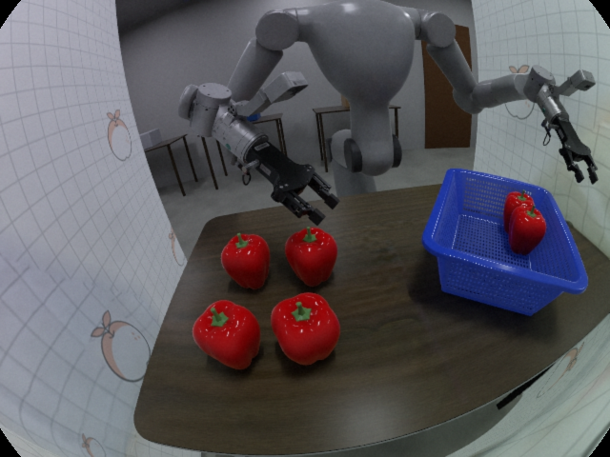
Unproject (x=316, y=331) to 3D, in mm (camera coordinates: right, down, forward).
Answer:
(13, 109, 250)

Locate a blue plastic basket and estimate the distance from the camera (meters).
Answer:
(444,227), 0.380 meters

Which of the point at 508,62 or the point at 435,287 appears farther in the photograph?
the point at 508,62

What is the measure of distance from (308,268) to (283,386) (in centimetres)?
17.4

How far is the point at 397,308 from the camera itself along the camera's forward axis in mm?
355

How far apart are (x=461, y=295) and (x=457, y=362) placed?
0.122 metres

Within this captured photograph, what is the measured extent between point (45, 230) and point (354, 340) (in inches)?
24.23

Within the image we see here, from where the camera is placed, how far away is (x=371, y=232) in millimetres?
535

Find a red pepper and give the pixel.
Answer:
(532, 224)

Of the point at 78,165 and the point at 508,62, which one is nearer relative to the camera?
the point at 78,165

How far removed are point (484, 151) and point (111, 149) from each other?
4.825ft

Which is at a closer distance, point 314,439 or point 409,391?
point 314,439

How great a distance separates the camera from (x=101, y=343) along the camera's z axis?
402 millimetres

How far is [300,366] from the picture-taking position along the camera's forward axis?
0.299m

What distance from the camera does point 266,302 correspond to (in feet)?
1.333

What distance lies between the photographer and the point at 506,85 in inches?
16.89

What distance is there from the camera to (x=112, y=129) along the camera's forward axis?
2.090 feet

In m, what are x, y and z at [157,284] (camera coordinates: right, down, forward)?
(-0.546, 0.207, 0.807)

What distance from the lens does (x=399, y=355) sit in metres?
0.288
